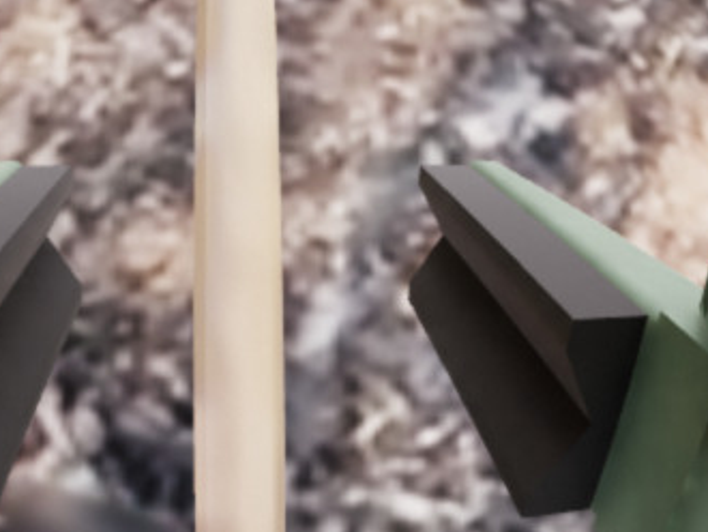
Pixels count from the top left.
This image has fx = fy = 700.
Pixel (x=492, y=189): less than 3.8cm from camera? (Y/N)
N

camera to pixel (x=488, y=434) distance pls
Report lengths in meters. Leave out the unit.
0.073

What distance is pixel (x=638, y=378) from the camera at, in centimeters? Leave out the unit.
5.7

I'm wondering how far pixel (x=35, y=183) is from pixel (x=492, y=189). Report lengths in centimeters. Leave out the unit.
5.9

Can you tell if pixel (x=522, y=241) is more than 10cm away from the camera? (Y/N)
N

